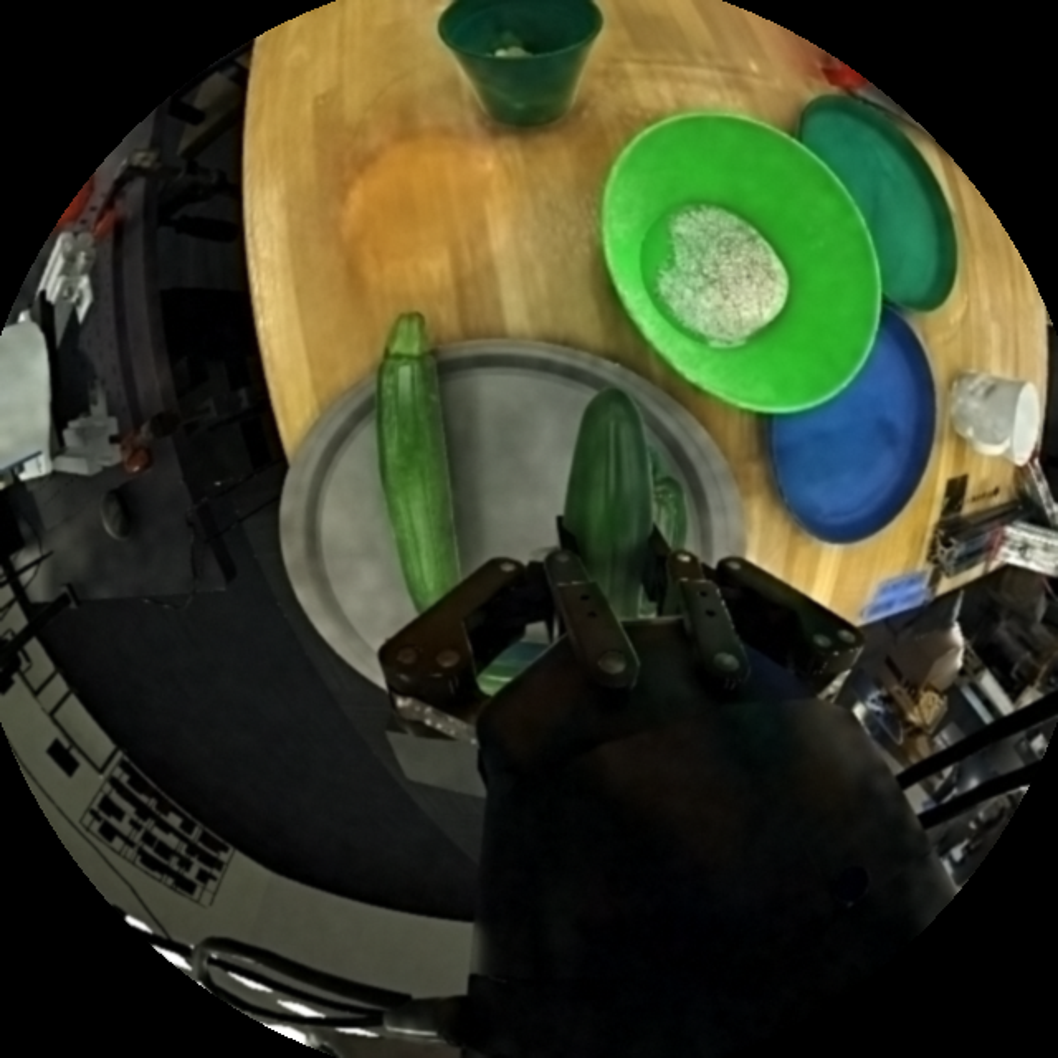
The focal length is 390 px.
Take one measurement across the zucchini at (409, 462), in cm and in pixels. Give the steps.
Physical span ≈ 3.8 cm
Opposite edges: (378, 466), (446, 458)
Span in pixels = √((446 − 378)² + (466 − 458)²) = 68 px
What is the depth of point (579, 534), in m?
0.147
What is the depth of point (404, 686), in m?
0.081
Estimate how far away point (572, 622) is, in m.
0.090
